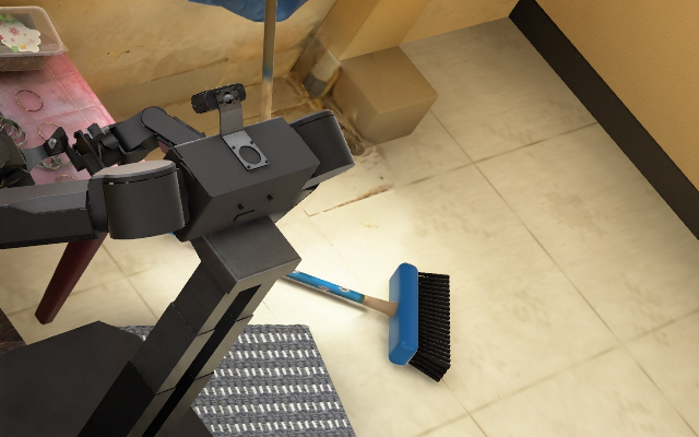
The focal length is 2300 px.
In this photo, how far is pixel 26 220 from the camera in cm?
363.3

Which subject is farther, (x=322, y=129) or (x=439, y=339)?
(x=439, y=339)

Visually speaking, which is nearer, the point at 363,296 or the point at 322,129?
the point at 322,129

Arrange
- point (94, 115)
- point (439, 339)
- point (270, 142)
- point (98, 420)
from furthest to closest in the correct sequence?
point (439, 339), point (94, 115), point (98, 420), point (270, 142)

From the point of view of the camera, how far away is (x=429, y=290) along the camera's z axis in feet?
17.363

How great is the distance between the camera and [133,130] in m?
4.311

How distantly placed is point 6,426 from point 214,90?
0.850 m

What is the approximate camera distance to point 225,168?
3.696 metres

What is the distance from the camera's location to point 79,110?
4.526 metres

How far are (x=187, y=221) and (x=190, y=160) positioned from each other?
0.098m

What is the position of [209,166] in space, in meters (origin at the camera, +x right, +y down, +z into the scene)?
(-0.225, -0.083, 3.680)

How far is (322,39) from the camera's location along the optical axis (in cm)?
556.8

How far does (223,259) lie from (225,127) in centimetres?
21.6

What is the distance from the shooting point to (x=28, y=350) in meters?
4.338

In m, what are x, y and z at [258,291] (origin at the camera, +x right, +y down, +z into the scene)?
(-0.153, 0.122, 3.848)

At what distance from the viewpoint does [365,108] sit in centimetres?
552.5

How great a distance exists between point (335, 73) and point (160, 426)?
5.495 ft
